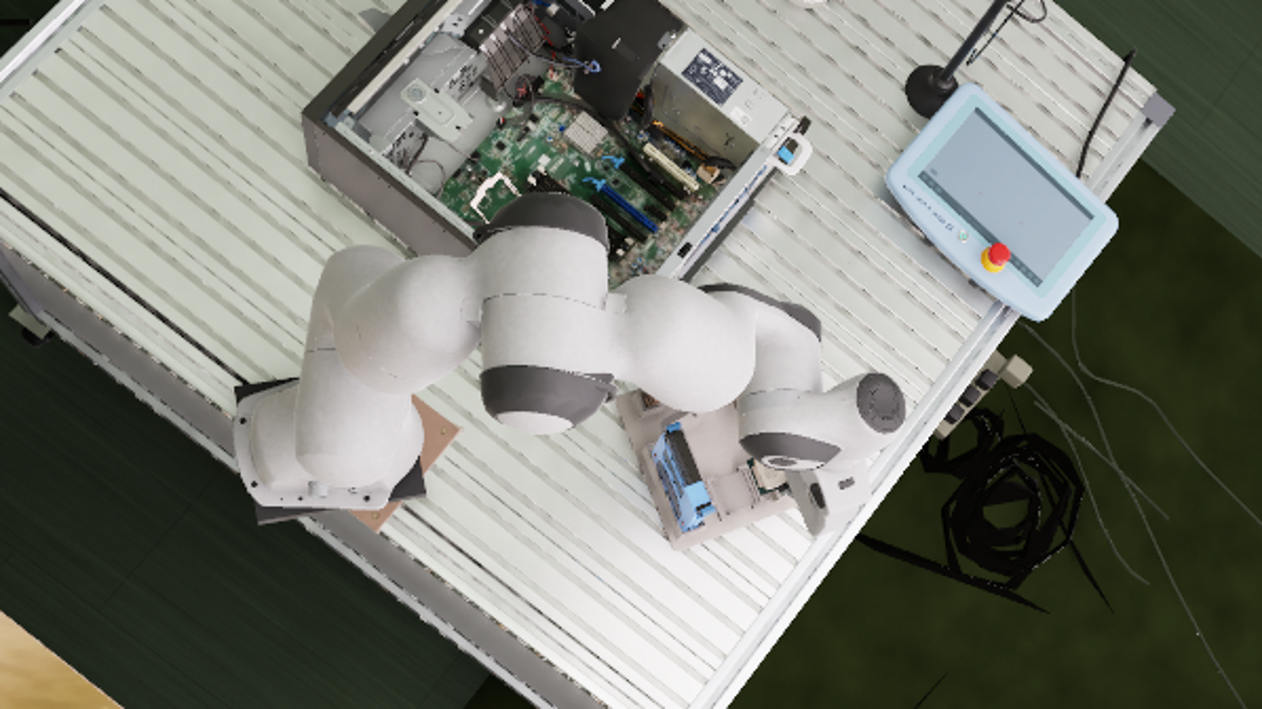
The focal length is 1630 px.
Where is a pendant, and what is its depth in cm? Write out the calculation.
Position in the image: (1035, 201)
Opposite edges: (959, 86), (1118, 223)
Size in pixels = sqrt((1118 - 959)^2 + (223 - 86)^2) = 210 px
True size ≈ 29.3 cm
Distance from the camera = focal length * true size / size in pixels = 1630 * 29.3 / 210 = 227.4 cm
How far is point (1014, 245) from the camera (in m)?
2.253
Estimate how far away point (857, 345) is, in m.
2.226
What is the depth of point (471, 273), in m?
1.462
